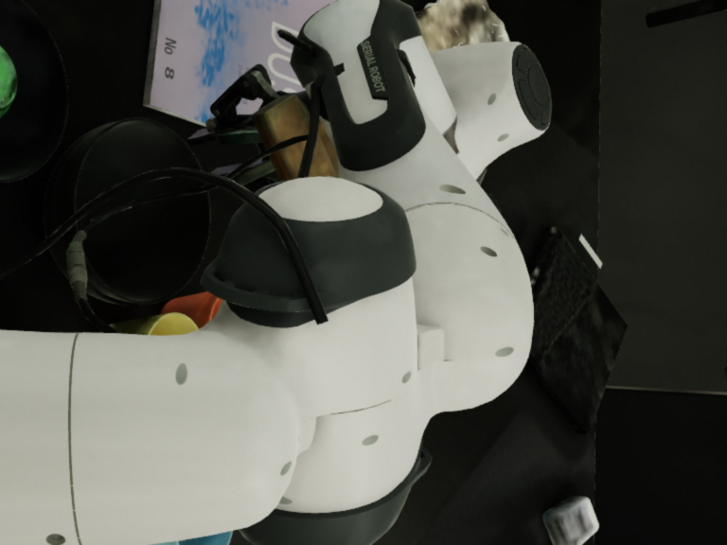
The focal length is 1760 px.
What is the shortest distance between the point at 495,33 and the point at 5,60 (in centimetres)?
82.8

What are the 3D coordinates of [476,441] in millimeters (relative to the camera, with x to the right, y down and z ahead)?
(136, 203, 2119)

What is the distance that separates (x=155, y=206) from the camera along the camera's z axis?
166.1 cm

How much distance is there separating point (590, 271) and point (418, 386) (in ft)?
4.468

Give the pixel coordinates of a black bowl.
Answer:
(48, 229)

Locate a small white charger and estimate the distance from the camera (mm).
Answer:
(573,519), 2229 mm

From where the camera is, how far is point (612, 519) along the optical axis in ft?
9.237

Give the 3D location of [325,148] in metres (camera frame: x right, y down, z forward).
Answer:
(-0.031, -0.102, 1.438)

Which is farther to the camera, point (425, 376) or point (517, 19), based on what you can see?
point (517, 19)

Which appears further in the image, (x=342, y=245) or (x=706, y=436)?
(x=706, y=436)

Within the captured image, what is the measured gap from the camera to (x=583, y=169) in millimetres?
2319

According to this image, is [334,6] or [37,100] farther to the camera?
[37,100]

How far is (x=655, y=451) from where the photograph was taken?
2.774m

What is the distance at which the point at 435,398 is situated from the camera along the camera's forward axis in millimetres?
1014

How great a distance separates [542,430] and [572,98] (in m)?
0.435

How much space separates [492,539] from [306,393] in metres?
1.262

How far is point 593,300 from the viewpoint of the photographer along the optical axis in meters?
2.292

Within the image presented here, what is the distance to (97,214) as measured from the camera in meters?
1.619

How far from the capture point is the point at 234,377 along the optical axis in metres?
0.874
